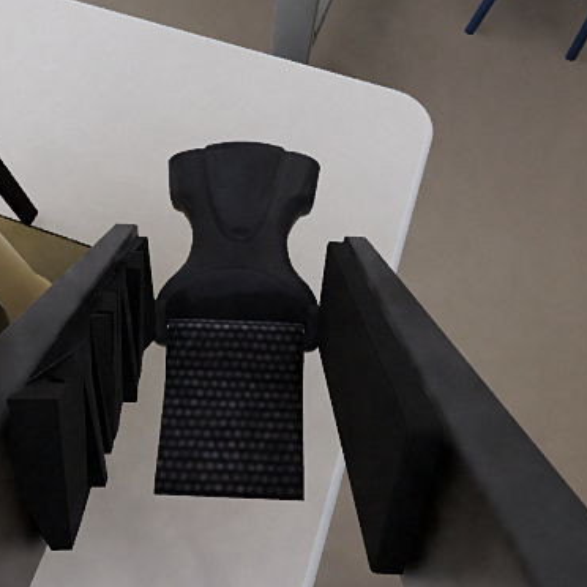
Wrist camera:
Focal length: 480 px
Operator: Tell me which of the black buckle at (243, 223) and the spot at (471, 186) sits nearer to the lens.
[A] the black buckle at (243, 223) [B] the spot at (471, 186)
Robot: [A]
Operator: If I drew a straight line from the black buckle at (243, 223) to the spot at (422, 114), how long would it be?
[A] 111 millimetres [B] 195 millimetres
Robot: [B]
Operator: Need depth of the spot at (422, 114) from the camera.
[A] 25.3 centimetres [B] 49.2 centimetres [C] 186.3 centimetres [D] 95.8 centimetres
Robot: [A]
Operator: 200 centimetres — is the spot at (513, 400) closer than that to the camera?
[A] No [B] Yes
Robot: [B]
